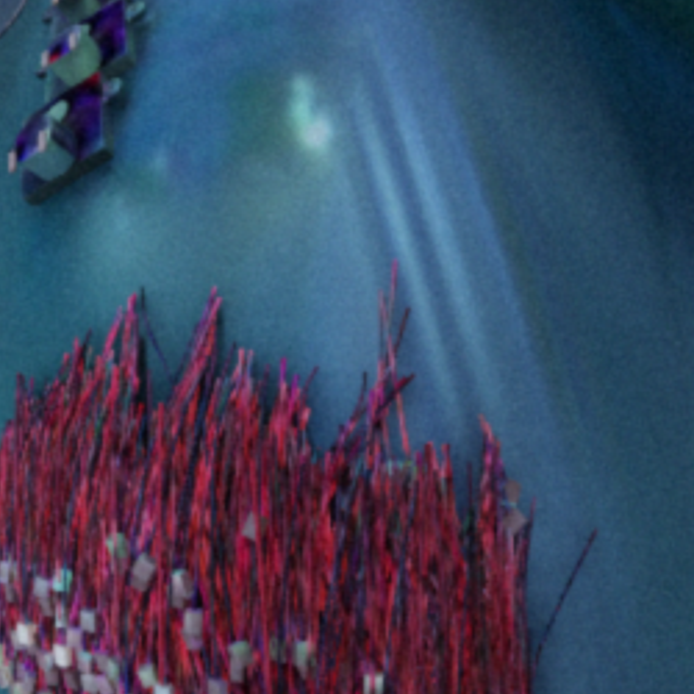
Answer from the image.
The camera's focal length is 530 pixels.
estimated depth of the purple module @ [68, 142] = 145 mm
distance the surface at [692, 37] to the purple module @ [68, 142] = 199 mm
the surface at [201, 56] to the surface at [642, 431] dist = 175 mm
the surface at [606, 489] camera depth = 112 mm
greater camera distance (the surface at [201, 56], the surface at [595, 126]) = the surface at [201, 56]
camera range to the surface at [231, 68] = 153 mm
